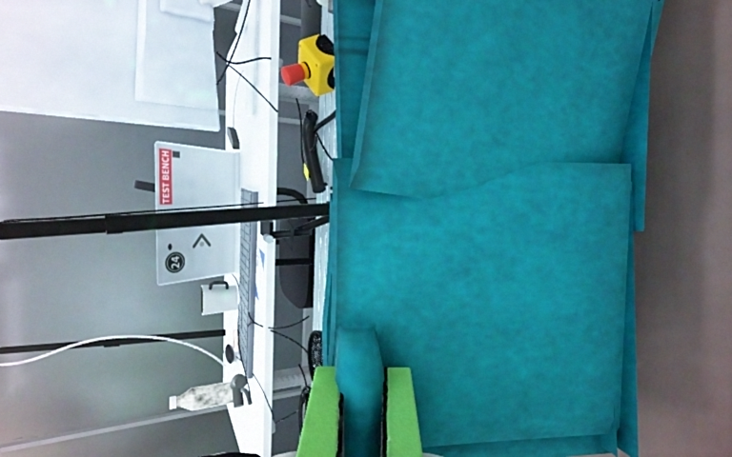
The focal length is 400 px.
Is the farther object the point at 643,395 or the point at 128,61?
the point at 128,61

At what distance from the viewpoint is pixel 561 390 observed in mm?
114

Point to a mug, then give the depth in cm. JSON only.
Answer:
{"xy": [223, 294], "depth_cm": 115.9}

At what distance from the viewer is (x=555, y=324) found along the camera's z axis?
11.3 centimetres

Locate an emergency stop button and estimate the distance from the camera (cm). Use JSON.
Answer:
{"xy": [313, 49], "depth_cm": 71.8}

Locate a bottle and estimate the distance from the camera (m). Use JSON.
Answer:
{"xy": [194, 401], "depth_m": 1.092}

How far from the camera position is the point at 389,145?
3.93 inches

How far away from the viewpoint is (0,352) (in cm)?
113.6

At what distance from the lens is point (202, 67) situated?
2.567 ft

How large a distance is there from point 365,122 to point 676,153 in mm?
115

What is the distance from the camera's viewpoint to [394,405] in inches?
3.46

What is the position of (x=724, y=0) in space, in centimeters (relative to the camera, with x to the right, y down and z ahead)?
(11.3, -7.2, 12.7)

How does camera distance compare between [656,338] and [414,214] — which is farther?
[656,338]

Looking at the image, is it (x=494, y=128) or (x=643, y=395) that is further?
(x=643, y=395)

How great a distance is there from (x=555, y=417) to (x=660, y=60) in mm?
128

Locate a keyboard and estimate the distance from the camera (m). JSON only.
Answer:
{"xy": [249, 302], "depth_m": 0.958}

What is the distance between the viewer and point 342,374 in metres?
0.093

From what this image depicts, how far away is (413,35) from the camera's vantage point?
0.097 m

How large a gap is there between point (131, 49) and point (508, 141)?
2.860 feet

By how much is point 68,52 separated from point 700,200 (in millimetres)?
903

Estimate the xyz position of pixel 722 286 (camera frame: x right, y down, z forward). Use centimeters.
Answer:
(11.3, 1.8, 12.8)
